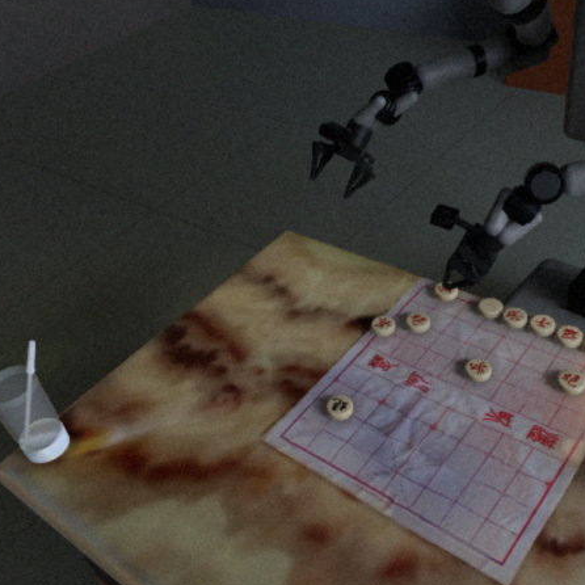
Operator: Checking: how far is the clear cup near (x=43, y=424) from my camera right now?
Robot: 114.2 cm
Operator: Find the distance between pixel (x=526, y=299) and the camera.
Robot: 169.6 cm
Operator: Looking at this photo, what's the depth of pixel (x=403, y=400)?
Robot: 115.0 cm
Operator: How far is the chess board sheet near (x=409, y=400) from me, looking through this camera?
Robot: 114.8 cm
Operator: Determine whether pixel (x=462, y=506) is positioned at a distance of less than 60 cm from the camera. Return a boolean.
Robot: false
